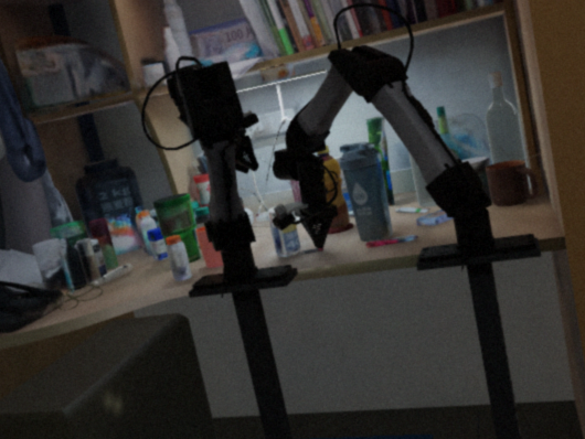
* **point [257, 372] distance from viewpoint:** 136 cm.
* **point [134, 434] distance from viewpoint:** 176 cm.
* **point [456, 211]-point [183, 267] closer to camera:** Point [456, 211].
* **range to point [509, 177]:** 154 cm.
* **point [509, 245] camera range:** 116 cm.
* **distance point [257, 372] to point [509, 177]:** 73 cm.
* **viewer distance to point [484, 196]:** 120 cm.
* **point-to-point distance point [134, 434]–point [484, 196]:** 112 cm.
